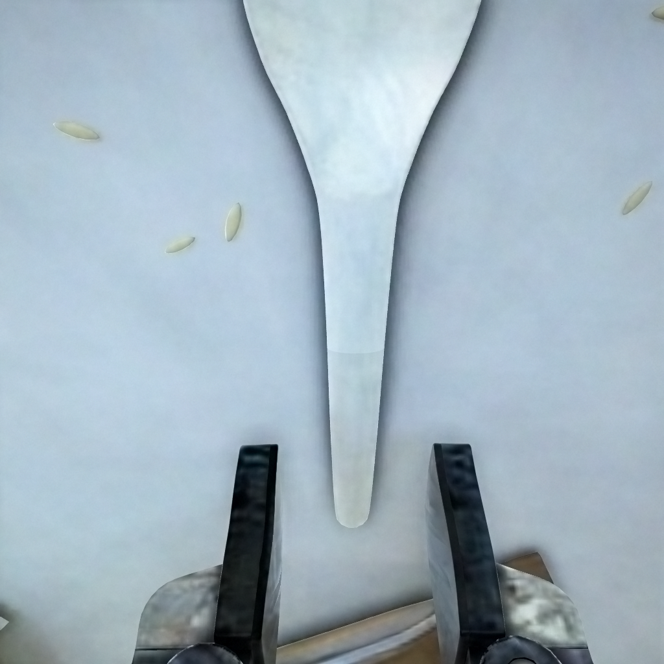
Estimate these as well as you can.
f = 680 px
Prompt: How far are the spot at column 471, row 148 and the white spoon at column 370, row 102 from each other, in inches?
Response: Somewhere around 0.8 in.

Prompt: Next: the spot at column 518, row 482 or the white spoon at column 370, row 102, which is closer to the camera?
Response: The white spoon at column 370, row 102, I think.

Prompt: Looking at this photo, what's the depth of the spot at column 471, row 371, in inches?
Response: I'd estimate 5.7 in.

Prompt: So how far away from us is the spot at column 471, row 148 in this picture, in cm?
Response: Around 11.9 cm.

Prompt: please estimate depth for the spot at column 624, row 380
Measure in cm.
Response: Depth: 14.7 cm.

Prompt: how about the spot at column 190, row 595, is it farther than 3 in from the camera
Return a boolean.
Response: True

